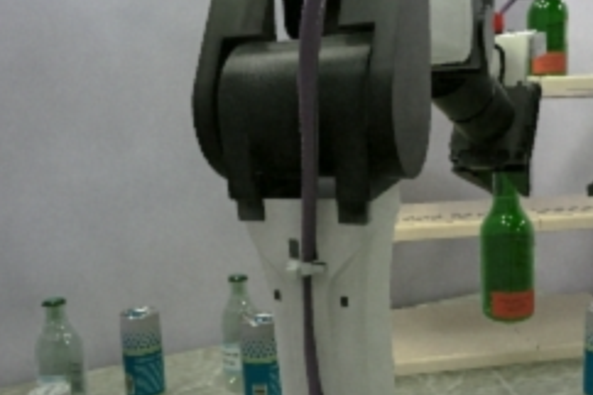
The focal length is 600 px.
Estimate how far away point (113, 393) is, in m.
0.879
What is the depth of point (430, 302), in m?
1.279
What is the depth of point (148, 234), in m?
0.988
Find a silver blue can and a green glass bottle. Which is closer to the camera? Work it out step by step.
Silver blue can: at (153, 391), depth: about 81.7 cm
Green glass bottle: at (508, 283), depth: about 65.9 cm
Compare the depths: 65.9 < 81.7
Answer: green glass bottle
